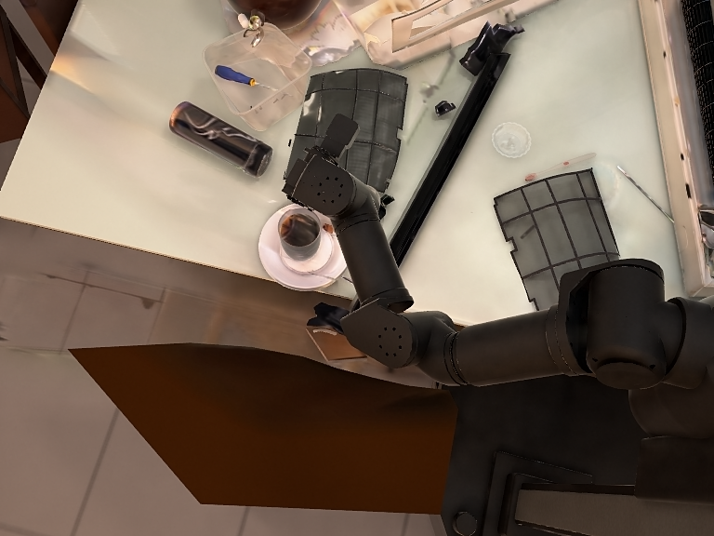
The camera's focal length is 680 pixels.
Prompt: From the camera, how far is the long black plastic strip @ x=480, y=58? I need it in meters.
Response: From where the picture was taken, the long black plastic strip @ x=480, y=58 is about 1.48 m away.

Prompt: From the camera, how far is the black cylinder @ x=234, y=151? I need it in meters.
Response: From where the picture was taken, the black cylinder @ x=234, y=151 is about 1.36 m away.

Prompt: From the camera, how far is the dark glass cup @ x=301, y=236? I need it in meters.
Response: From where the picture was taken, the dark glass cup @ x=301, y=236 is about 1.31 m away.

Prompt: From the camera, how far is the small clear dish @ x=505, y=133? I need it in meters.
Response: From where the picture was taken, the small clear dish @ x=505, y=133 is about 1.48 m away.

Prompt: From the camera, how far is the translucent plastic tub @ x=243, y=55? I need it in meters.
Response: From where the picture was taken, the translucent plastic tub @ x=243, y=55 is about 1.48 m away.

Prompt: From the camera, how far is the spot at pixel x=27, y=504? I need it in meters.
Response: From where the picture was taken, the spot at pixel x=27, y=504 is about 1.91 m away.

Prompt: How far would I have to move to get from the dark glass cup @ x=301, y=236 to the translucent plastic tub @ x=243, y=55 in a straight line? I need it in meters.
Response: A string stretched from the dark glass cup @ x=301, y=236 to the translucent plastic tub @ x=243, y=55 would measure 0.46 m.

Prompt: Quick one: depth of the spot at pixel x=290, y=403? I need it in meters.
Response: In this image, the depth of the spot at pixel x=290, y=403 is roughly 1.55 m.

